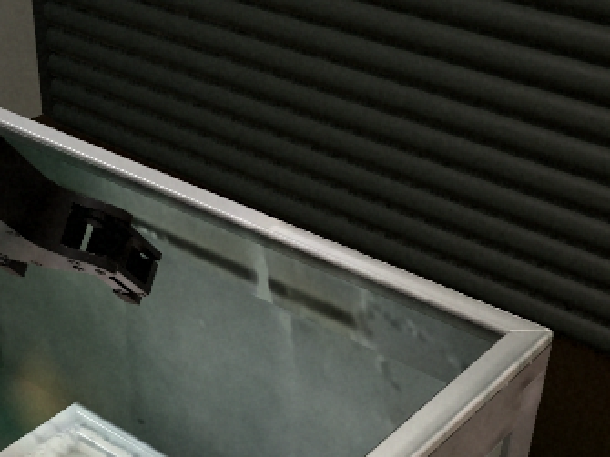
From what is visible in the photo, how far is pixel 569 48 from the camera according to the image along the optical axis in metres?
2.228

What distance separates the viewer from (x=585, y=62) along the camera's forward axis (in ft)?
7.333

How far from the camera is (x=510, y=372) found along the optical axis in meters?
0.602

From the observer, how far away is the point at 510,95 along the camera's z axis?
234.1cm

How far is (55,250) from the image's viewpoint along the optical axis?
0.391 meters

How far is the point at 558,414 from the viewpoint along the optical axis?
2.277m

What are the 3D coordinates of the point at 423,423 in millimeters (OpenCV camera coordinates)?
(59, 97, 559)

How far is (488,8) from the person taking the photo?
90.63 inches

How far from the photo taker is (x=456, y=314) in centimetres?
65.1

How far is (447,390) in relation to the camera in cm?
58.3
